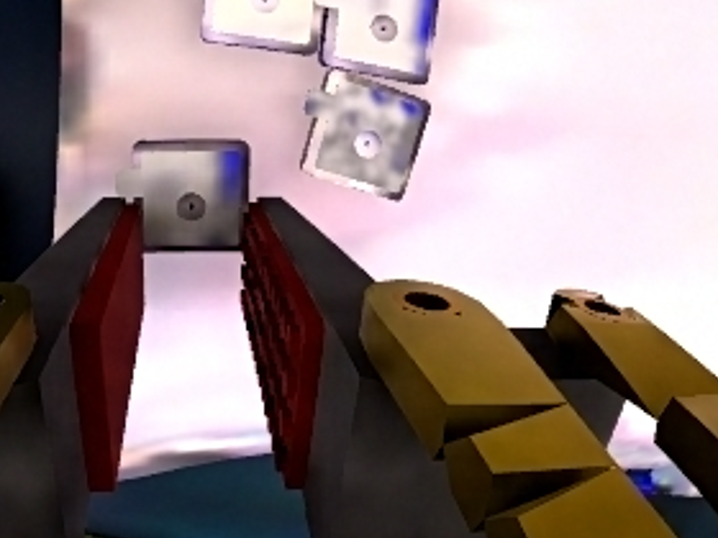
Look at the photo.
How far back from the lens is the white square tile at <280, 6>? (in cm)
I'd say 9.6 cm.
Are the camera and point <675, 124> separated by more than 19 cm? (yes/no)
no
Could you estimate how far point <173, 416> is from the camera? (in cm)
About 12.1 cm.
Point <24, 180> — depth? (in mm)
It's about 126 mm away.
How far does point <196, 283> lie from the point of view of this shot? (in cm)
Around 11.3 cm.
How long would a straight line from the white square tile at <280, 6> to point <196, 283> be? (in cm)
Looks like 5.7 cm.
